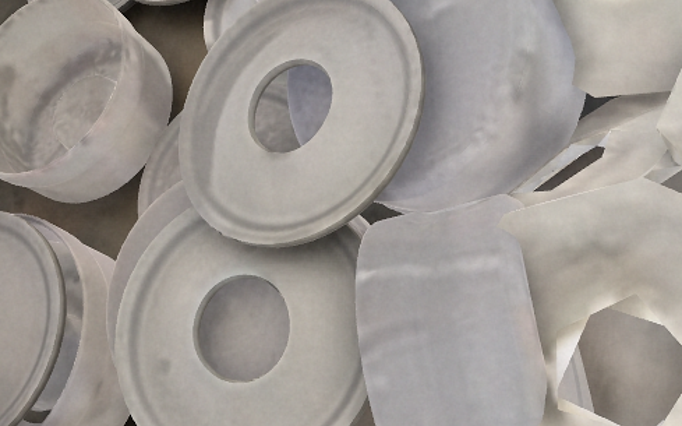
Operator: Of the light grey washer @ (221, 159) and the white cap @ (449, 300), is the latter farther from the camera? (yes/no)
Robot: No.
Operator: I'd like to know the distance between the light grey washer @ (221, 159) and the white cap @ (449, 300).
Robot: I get 64 mm.
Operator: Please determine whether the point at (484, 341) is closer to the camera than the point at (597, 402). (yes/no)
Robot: Yes.
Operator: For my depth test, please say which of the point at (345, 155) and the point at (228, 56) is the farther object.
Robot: the point at (228, 56)
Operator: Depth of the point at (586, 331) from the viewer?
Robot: Close to 171 mm.
